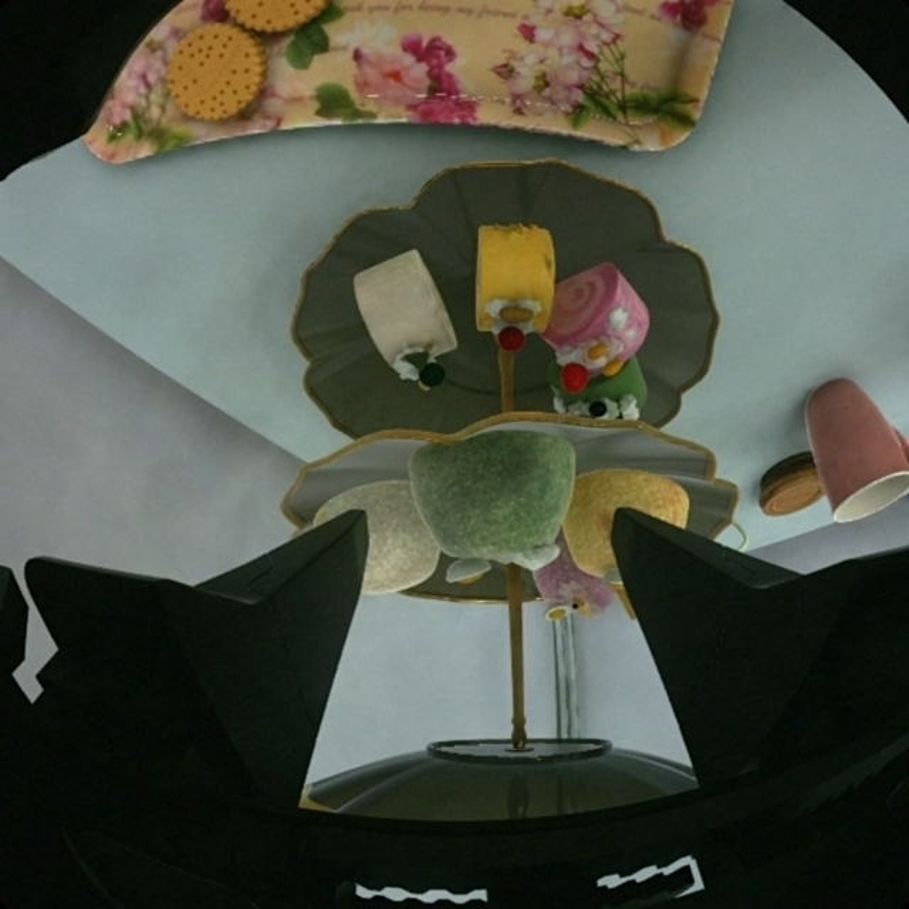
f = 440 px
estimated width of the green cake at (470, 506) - 0.05m
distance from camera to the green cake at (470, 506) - 0.12m
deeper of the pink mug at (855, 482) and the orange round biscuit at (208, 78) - the pink mug
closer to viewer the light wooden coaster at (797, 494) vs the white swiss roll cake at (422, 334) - the white swiss roll cake
